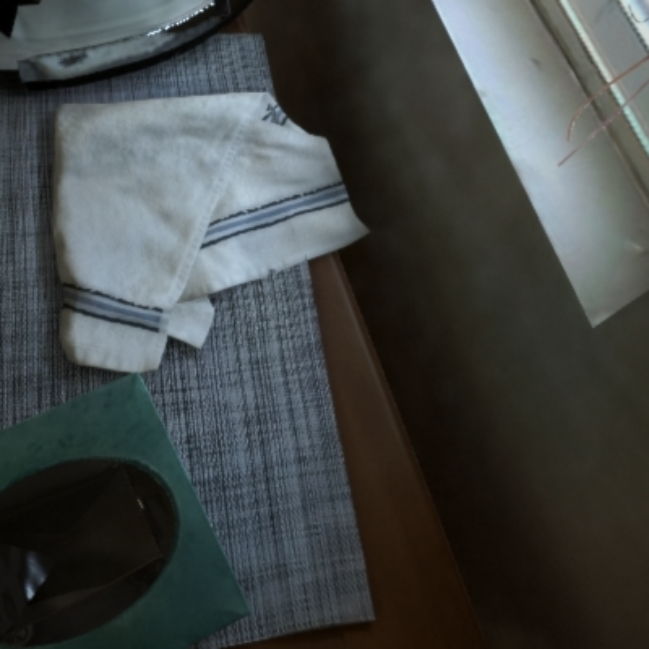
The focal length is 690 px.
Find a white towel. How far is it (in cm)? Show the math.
Position in the image: (193, 218)
Edges: (53, 241), (360, 221)
Apparent span = √((360 − 53)² + (241 − 221)²) = 308 px
Real span ≈ 21.4 cm
Distance = focal length × real span / apparent span = 690 × 21.4 / 308 = 47.9 cm
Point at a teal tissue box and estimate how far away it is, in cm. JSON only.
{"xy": [52, 508], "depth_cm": 28.3}
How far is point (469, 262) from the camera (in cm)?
47.6
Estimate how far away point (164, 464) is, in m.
0.29
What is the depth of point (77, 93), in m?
0.51
